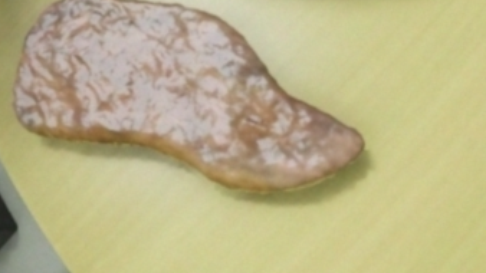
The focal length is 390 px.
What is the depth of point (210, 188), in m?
0.14
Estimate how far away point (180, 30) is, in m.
0.14
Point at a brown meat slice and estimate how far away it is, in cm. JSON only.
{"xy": [190, 81], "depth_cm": 13.4}
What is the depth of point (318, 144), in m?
0.12
